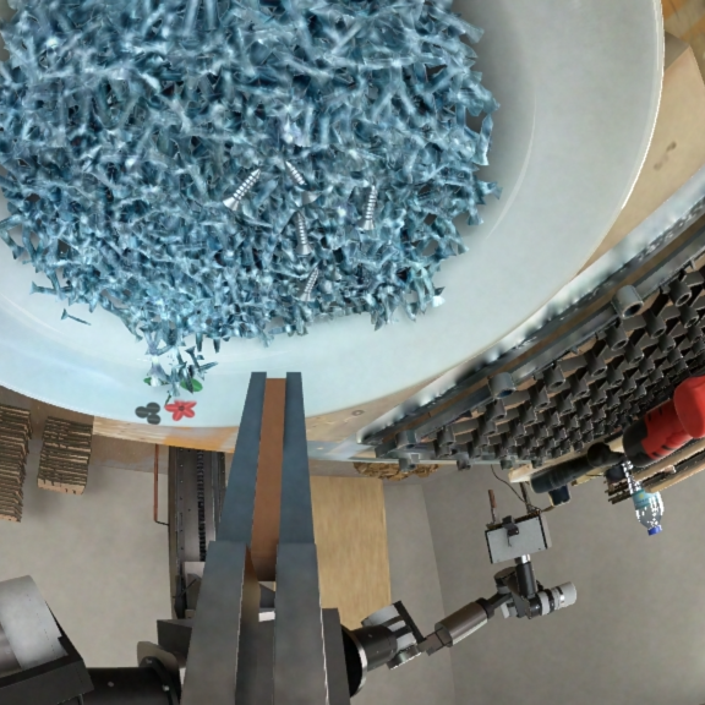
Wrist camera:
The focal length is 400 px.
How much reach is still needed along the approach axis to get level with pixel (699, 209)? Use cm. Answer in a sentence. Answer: The fingertips would draw even with pixel (699, 209) after a forward move of 4.1 centimetres.
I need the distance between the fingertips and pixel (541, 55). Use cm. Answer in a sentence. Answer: Measured from the fingertips, pixel (541, 55) is 10.3 centimetres away.
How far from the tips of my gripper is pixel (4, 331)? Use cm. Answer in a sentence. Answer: The gap between the jaw tips and pixel (4, 331) is about 9.3 centimetres.
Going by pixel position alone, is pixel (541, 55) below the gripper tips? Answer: No.
